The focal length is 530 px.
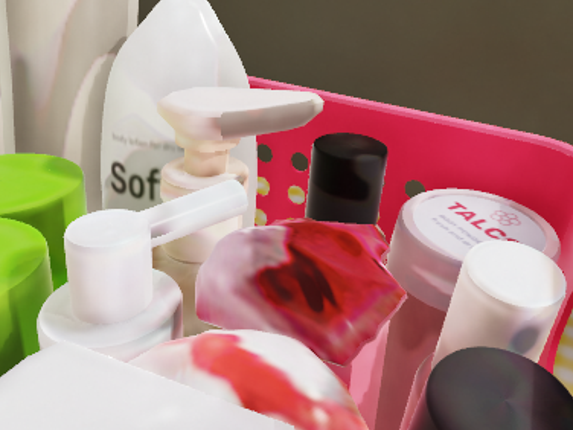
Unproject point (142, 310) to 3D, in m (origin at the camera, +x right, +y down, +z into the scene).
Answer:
(-0.028, 0.018, 0.120)

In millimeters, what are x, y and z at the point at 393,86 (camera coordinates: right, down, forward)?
(123, -147, 578)

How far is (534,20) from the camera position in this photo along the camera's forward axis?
46.3 cm

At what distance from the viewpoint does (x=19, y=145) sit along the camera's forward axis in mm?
215

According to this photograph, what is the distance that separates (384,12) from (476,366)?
1.724 feet

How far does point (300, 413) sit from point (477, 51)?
0.507 meters

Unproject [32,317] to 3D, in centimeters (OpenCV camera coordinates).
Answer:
(-5.3, 2.1, 13.2)

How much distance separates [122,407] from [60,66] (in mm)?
155

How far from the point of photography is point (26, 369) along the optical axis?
86mm

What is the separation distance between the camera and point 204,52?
18.5cm

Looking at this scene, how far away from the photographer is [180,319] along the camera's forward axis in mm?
125

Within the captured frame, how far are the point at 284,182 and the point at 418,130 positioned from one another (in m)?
0.060

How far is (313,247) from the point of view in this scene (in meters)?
0.122

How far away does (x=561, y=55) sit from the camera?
461 mm

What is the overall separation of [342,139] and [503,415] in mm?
101

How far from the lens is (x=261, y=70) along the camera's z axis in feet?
2.228

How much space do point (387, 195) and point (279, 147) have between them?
0.047 meters

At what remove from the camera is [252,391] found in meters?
0.083
